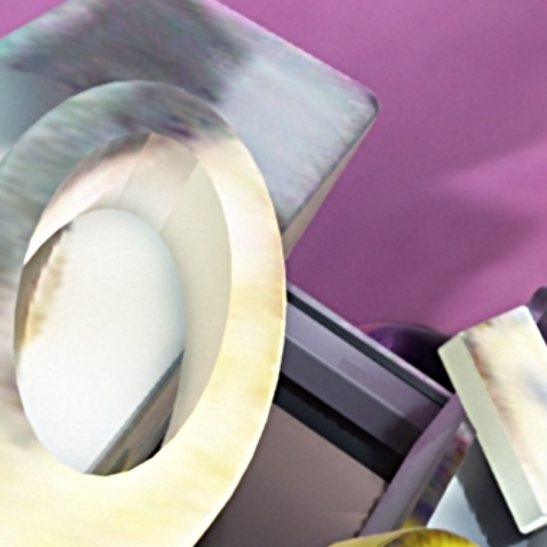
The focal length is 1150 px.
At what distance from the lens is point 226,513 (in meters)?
0.341

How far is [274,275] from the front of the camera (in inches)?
7.65

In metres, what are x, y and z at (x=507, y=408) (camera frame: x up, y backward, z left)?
(-0.029, -0.250, -0.050)

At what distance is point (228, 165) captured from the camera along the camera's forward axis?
0.207 m

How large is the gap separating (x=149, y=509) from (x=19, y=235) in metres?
0.047

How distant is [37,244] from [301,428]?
18.6cm

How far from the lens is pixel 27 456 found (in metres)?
0.153

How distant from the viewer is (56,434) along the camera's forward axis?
0.182 m

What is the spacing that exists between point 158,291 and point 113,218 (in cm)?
1.8

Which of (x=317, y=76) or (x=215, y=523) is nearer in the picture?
(x=317, y=76)

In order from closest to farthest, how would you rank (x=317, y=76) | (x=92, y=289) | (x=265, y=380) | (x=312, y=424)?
(x=265, y=380) → (x=92, y=289) → (x=317, y=76) → (x=312, y=424)

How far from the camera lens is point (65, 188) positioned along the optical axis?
0.193 meters

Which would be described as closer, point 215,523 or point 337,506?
point 215,523

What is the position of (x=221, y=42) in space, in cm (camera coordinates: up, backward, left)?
(5.4, -26.7, 1.2)

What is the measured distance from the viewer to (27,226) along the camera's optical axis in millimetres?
178

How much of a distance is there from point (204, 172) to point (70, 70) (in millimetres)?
52

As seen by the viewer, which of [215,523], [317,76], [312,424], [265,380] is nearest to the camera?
[265,380]

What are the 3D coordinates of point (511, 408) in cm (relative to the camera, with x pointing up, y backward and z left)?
(-2.9, -25.1, -5.2)

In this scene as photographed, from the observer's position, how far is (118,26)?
0.255m

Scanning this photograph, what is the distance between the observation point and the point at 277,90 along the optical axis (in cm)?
26.4

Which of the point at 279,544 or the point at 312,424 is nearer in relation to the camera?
the point at 279,544

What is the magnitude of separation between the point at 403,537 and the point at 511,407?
0.069m

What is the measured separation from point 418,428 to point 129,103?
0.587 ft
